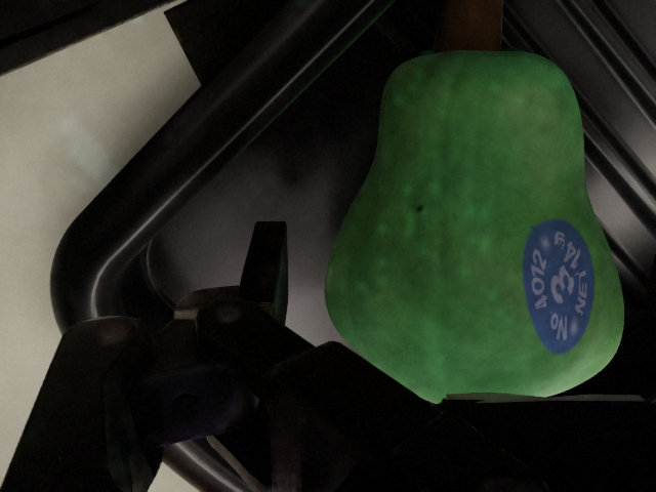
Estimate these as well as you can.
1. Let me check the distance from the spot at pixel (32, 357) to the pear located at (487, 199).
Around 6.2 inches
2. Measure the spot at pixel (281, 464) to the spot at pixel (81, 240), straight line.
Around 3.5 inches
3. is the camera less than 3 inches away from the pear located at (487, 199)
Yes or no?
No
4. Which is farther out, the spot at pixel (95, 290) or the spot at pixel (237, 294)?
The spot at pixel (95, 290)
